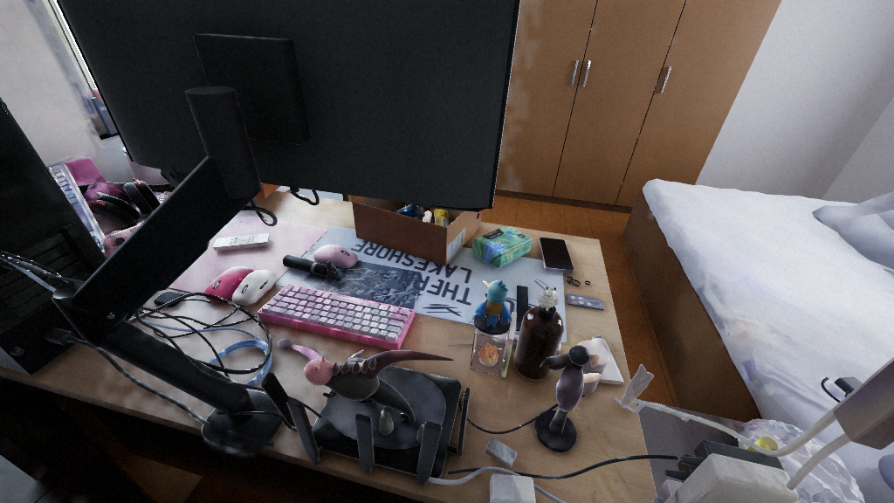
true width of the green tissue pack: 15 cm
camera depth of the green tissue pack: 93 cm
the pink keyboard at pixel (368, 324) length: 32 cm
